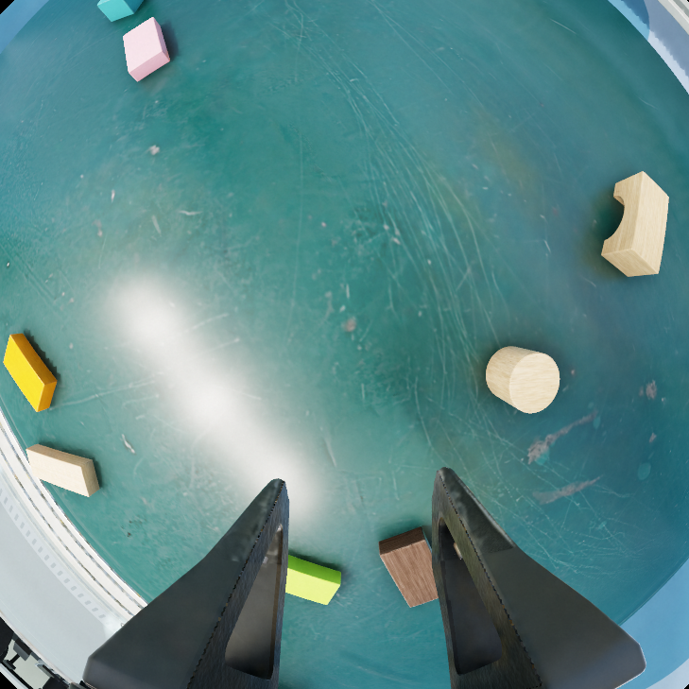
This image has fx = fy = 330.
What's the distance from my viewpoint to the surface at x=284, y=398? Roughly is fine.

The surface at x=284, y=398 appears at a camera distance of 17 cm.

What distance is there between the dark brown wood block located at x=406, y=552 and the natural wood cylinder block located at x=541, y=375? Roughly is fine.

A straight line from the dark brown wood block located at x=406, y=552 to the natural wood cylinder block located at x=541, y=375 would be 12 cm long.

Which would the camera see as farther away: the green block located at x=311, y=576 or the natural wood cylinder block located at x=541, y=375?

Between the green block located at x=311, y=576 and the natural wood cylinder block located at x=541, y=375, the greater distance from the camera belongs to the green block.

